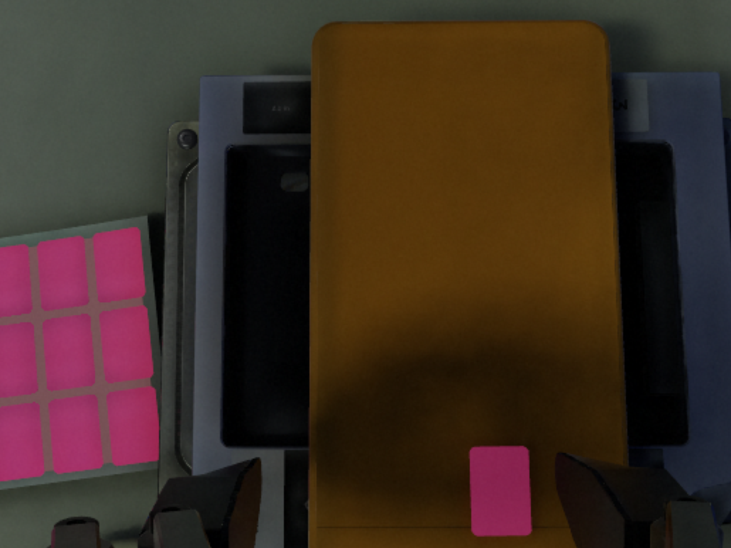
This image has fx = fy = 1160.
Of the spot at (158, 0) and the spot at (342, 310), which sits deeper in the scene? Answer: The spot at (158, 0)
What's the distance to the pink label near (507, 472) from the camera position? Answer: 25.0 cm
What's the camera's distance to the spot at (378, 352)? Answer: 25.6 cm
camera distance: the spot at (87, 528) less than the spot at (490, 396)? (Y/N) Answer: Y
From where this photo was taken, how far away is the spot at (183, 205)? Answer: 29.1 cm
